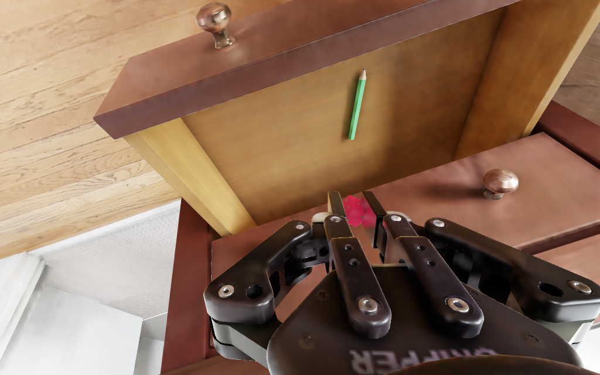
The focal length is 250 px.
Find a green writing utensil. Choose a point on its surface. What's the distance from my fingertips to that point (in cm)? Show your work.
Where the fingertips would meet: at (349, 204), depth ≈ 17.0 cm
Green writing utensil: at (362, 74), depth ≈ 24.8 cm
Ahead = object depth - fingertip depth = 24.8 - 17.0 = 7.8 cm
Right of the fingertips ≈ 2.9 cm
Down from the fingertips ≈ -12.5 cm
Total distance = √(ahead² + right² + down²) = √(7.8² + 2.9² + (-12.5)²) = 15.0 cm
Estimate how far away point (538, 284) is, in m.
0.081
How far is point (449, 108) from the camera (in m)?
0.315
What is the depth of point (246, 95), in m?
0.243
